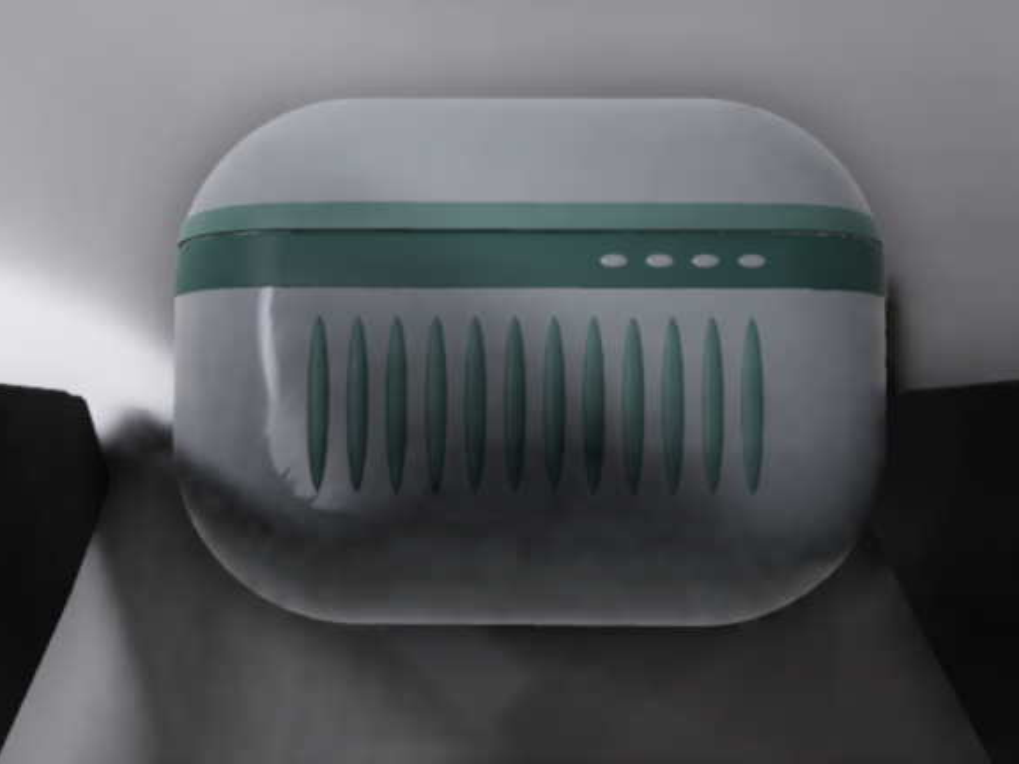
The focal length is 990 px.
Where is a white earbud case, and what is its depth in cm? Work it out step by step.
Location: (471, 280)
Opposite edges: (175, 362), (884, 362)
Span in pixels = 884 - 175 = 709 px
Real span: about 5.6 cm
Depth = focal length * real span / span in pixels = 990 * 5.6 / 709 = 7.8 cm
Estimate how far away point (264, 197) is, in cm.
7.6
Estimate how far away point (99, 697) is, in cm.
9.7
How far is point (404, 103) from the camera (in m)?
0.081
